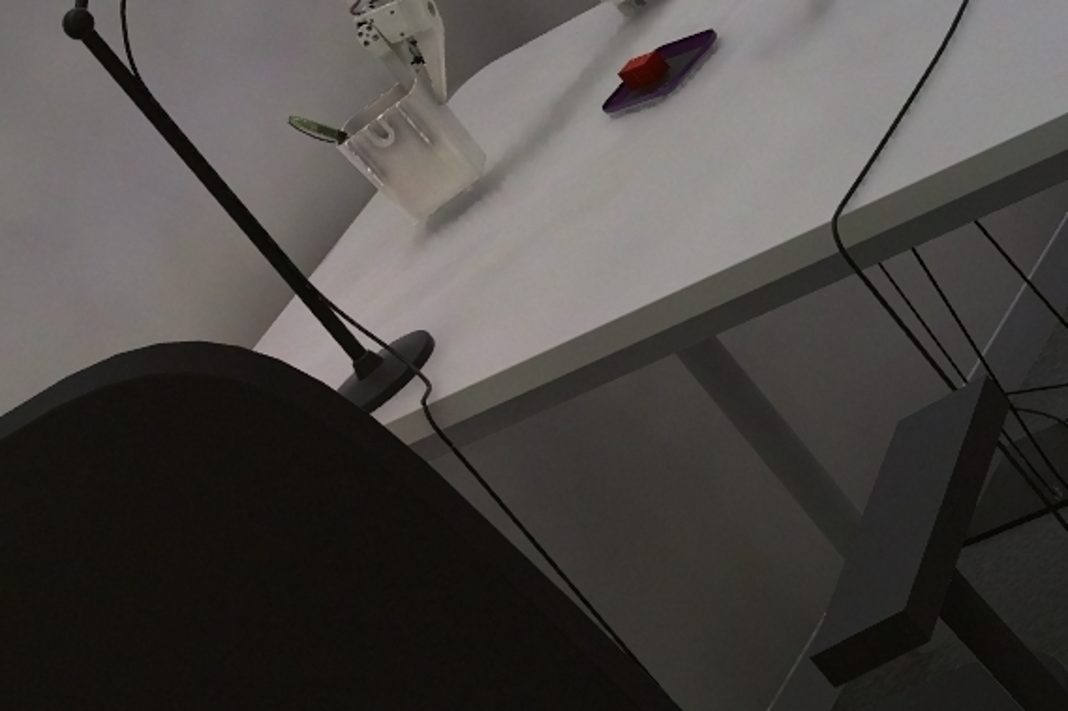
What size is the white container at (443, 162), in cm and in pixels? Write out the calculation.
Real size ≈ 11.6 cm
Edges: (373, 101), (450, 200)
Size in the image = √((450 - 373)² + (200 - 101)²) = 125 px
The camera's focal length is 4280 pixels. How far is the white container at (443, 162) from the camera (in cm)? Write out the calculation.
Distance from the camera = focal length × real size / size in the image = 4280 × 11.6 / 125 = 397.2 cm
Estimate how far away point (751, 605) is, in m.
4.250
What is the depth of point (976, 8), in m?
3.190
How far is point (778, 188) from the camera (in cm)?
316.8
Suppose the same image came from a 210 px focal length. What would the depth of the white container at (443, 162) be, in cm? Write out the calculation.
Distance from the camera = focal length × real size / size in the image = 210 × 11.6 / 125 = 19.5 cm
